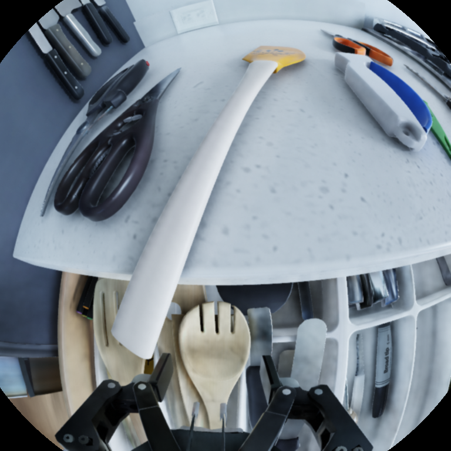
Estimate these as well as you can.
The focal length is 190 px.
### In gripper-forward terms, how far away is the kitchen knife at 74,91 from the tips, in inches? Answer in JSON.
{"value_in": 2.0}

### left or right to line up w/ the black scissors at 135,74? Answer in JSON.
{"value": "left"}

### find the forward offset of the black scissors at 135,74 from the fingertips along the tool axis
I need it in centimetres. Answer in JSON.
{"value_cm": 3.6}

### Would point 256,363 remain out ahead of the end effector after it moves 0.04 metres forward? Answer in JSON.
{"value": false}

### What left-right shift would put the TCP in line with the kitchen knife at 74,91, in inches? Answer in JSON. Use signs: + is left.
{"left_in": 9.2}

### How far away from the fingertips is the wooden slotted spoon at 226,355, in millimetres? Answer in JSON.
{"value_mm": 14}

